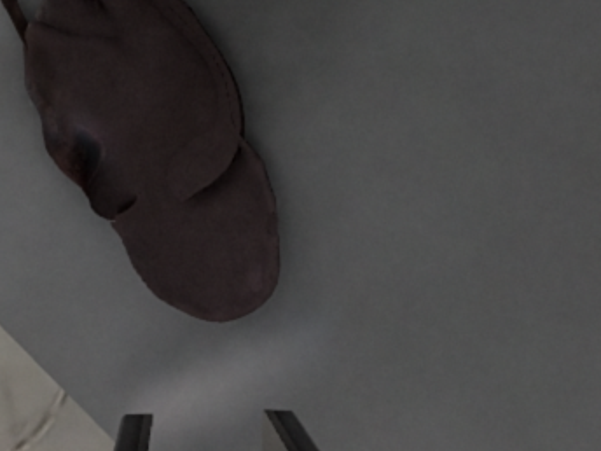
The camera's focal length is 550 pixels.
Q1. How far would I have to move to get from pixel <128, 381> to the dark baseball cap at <147, 67> in a straight line? Use centimetres. Round it. Reply in plain English.
A1. A straight line from pixel <128, 381> to the dark baseball cap at <147, 67> would be 23cm long.

Q2. What's the 3D distance pixel <371, 170> to pixel <62, 291>? Use centimetres. Round it. Reply in plain English.
A2. The estimated distance from pixel <62, 291> to pixel <371, 170> is 25cm.

Q3. From where this photo was taken, how far away is the dark baseball cap at <147, 67>? Use centimetres. Round it. Reply in plain English.
A3. The distance between the camera and the dark baseball cap at <147, 67> comes out to 37cm.

Q4. Straight-line distance, pixel <409, 212> to pixel <13, 422>? Use centimetres. Round it. Reply in plain English.
A4. Taking depth into account, pixel <409, 212> and pixel <13, 422> are 122cm apart.

Q5. Tell me how far into the scene pixel <409, 212> sits, measured from the camera. Use centimetres. Round it. Reply in plain English.
A5. In this image, the depth of pixel <409, 212> is roughly 37cm.

Q6. Please compare pixel <448, 350> and pixel <13, 422> and say which is nearer to the camera. Reply in plain English.
A6. Comparing how far pixel <448, 350> and pixel <13, 422> are from the camera, the nearer is pixel <448, 350>.

Q7. Kindly provide the distance between pixel <448, 350> and pixel <285, 231>. Use centimetres. Round it. Reply in plain English.
A7. Measured point to point, pixel <448, 350> and pixel <285, 231> are 12cm apart.

